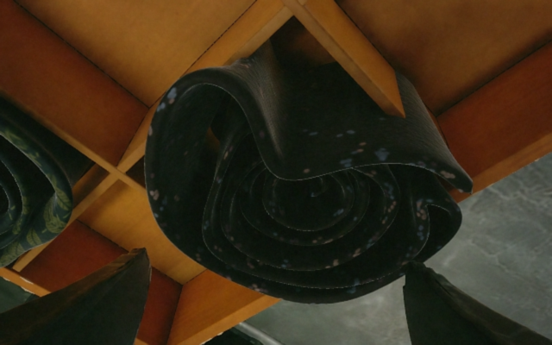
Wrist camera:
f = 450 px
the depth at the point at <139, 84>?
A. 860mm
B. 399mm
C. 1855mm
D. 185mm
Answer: D.
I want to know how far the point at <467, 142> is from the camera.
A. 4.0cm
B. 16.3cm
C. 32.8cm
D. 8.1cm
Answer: B.
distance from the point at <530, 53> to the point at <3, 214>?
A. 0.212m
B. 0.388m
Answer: A.
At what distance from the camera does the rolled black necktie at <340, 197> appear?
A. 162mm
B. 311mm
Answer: A.
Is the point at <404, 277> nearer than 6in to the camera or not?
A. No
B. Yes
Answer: A.
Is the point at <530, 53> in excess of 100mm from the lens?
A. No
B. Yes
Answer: B.
